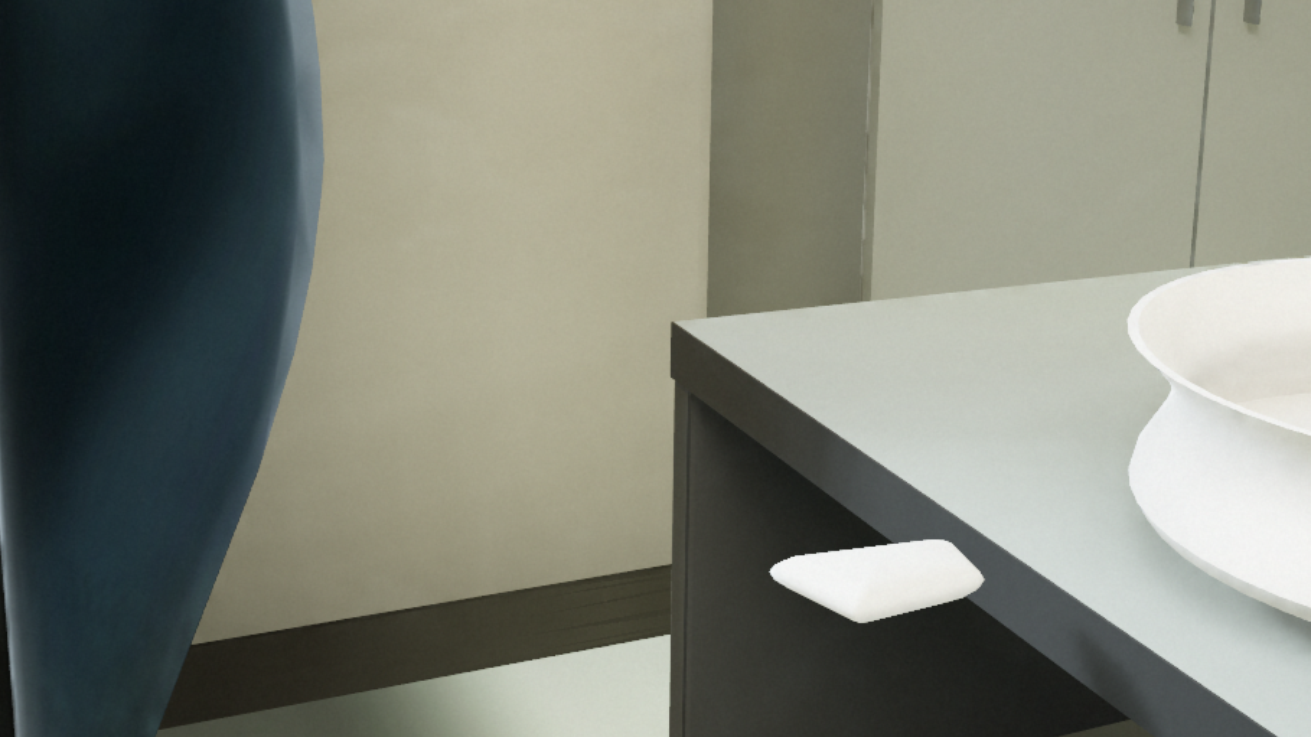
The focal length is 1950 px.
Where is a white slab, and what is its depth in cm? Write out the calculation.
Pixel: (866, 586)
Edges: (799, 593), (977, 570)
Span in pixels = √((977 − 799)² + (593 − 570)²) = 179 px
Actual span ≈ 4.6 cm
Distance = focal length × actual span / span in pixels = 1950 × 4.6 / 179 = 50.1 cm
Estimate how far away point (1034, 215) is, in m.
2.269
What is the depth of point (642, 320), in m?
2.581
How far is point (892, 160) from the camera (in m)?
2.157
